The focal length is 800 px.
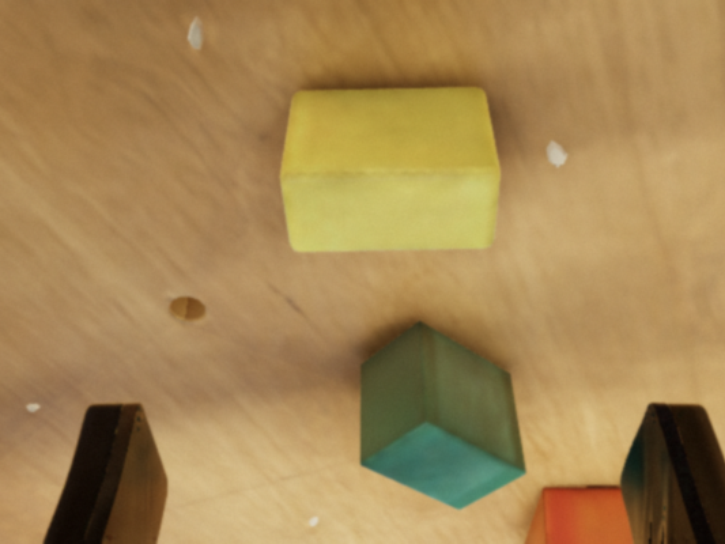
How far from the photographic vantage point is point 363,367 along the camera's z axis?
0.692 ft

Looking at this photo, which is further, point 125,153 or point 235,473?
point 235,473

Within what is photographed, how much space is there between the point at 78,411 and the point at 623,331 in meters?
0.153

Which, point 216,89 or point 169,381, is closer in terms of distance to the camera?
point 216,89

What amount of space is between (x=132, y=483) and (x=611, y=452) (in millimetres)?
180

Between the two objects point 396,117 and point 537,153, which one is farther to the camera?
point 537,153

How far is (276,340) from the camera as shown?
209 mm

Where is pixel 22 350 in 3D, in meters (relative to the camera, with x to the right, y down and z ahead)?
(-0.090, 0.021, 0.212)

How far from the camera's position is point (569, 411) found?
0.230 m

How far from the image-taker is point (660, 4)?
0.143m

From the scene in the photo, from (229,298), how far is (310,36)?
74mm

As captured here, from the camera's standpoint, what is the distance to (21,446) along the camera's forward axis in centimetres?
24.4

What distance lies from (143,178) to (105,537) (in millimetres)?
96

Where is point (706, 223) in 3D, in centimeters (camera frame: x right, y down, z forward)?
(7.8, -1.1, 17.9)

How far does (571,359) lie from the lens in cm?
21.3

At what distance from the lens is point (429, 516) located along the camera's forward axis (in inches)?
10.72

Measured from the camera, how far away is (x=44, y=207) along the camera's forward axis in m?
0.178
